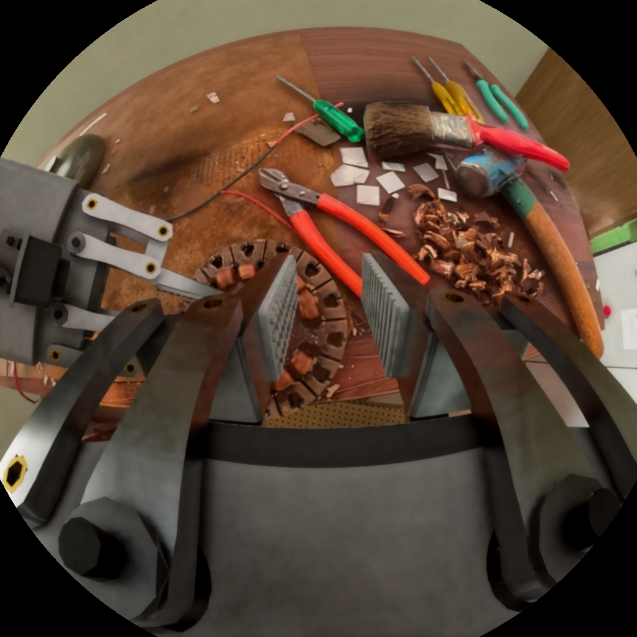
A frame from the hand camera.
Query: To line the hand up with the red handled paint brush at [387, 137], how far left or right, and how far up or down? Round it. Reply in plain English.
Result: The planar move that aligns the end effector with the red handled paint brush is 6 cm to the right and 10 cm up.
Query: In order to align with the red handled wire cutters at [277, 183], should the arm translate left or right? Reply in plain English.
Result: To bring the tool in line with the red handled wire cutters, nudge it left.
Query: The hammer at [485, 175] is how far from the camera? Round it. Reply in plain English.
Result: The hammer appears at a camera distance of 15 cm.
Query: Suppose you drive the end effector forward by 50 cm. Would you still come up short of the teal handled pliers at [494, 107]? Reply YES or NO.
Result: NO
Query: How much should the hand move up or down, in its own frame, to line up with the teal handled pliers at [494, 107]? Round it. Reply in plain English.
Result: The vertical component of the teal handled pliers at [494, 107]'s offset from the gripper axis, in the wrist image, is 20 cm up.
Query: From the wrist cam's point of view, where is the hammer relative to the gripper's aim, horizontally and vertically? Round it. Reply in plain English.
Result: Lining up the fingers on the hammer means moving them 14 cm to the right and 7 cm up.
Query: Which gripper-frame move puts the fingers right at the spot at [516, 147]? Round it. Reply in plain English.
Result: Using the gripper's own axes, the move from the fingertips to the spot at [516, 147] is 18 cm to the right, 11 cm up and 11 cm forward.
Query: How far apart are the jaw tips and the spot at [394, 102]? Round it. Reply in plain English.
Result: Straight-line range from the fingertips to the spot at [394, 102]: 21 cm.
